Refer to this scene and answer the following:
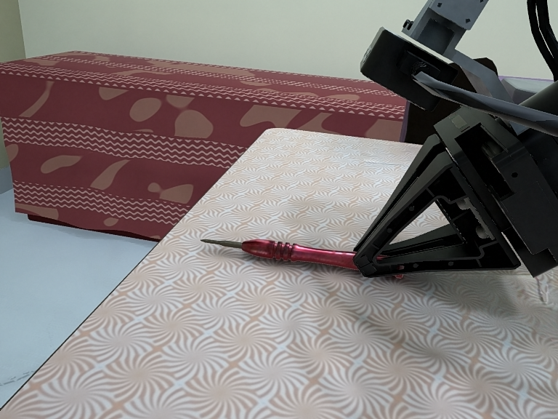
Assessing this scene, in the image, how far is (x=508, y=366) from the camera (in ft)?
0.727

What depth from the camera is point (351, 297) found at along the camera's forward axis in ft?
0.866

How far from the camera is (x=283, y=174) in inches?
17.12

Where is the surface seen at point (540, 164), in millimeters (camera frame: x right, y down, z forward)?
(121, -21, 226)

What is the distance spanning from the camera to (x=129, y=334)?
0.224 meters

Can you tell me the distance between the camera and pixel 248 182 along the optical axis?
410mm

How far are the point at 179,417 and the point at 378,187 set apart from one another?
0.285 meters

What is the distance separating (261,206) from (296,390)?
18.5 centimetres

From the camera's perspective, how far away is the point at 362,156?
0.499 m

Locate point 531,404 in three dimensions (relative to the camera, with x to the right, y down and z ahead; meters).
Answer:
(0.103, 0.080, 0.201)

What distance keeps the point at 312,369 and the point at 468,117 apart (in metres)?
0.155

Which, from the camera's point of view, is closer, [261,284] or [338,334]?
[338,334]

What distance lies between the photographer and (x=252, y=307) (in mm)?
250

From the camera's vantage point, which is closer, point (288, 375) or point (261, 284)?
point (288, 375)

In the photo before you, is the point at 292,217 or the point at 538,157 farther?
the point at 292,217

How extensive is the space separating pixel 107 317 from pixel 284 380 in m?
0.091

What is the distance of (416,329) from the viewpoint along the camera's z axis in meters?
0.242
